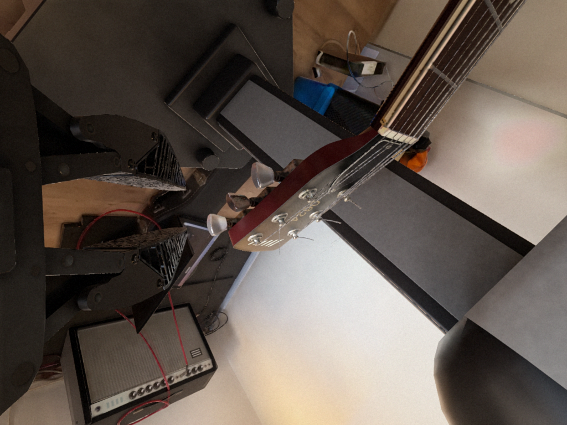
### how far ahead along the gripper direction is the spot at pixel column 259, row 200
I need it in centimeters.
I'd say 4.1 centimeters.

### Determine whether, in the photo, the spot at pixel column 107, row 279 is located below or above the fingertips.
The spot at pixel column 107, row 279 appears below the fingertips in the photo.

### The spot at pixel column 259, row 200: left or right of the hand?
Pretty sure it's right.

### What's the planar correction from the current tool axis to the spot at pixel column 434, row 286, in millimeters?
Move 241 millimeters right and 101 millimeters down.

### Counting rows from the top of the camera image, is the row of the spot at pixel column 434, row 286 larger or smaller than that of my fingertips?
The row number is larger for the spot at pixel column 434, row 286.

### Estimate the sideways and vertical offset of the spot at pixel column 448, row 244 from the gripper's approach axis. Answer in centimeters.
You'd move 26.3 centimeters right and 4.9 centimeters down.

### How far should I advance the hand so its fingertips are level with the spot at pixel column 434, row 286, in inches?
7.2 inches along the approach axis.

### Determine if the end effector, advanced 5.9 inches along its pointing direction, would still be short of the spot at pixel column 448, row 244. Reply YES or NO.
YES.

